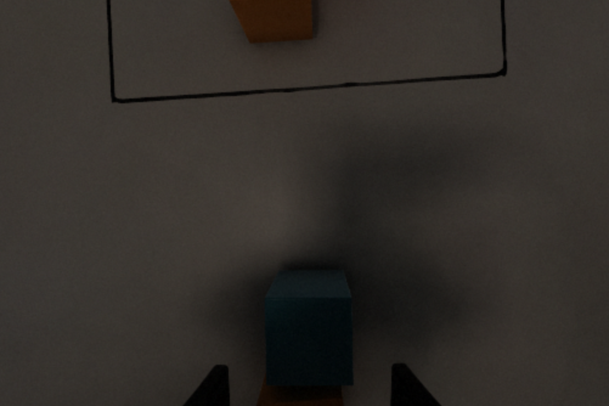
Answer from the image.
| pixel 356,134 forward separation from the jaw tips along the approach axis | 6 centimeters |
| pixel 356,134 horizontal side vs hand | right |
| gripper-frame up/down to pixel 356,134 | 11 centimeters up |
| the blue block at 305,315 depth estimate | 12 centimeters |
